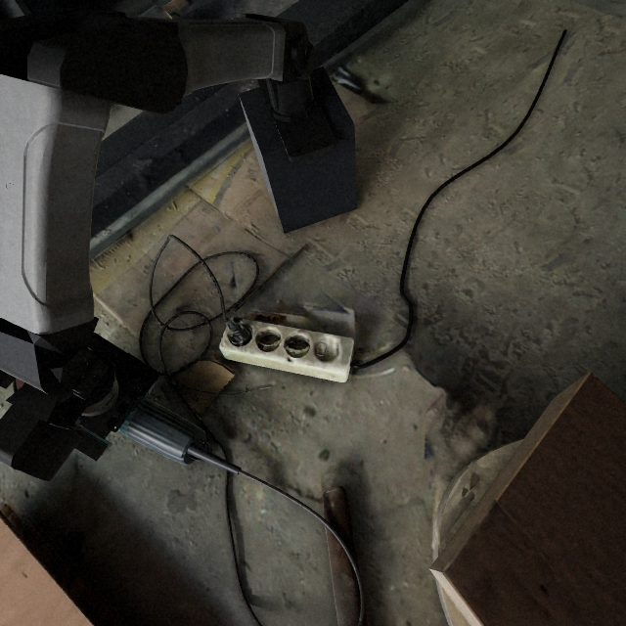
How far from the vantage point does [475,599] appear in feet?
1.317

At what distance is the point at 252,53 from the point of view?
489 mm

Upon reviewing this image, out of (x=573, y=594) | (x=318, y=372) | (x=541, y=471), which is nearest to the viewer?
(x=573, y=594)

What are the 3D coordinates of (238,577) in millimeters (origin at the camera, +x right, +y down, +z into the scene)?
(-94, 332, 562)

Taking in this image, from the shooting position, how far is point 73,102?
0.305 m

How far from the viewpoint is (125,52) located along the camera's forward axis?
0.315 meters

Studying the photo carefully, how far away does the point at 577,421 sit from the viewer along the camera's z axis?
45.8 cm

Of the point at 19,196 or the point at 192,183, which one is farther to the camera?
the point at 192,183

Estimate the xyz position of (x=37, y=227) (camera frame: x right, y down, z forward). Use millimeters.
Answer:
(-200, -62, 326)

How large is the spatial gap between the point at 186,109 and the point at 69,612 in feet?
2.684

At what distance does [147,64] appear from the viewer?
0.336 meters

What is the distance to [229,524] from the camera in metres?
0.591

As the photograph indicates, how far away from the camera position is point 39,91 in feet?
0.955

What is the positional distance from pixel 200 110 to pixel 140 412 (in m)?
0.567

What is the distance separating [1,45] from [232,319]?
452 millimetres

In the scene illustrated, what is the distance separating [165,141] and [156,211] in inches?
4.99

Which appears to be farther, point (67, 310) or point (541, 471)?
point (541, 471)
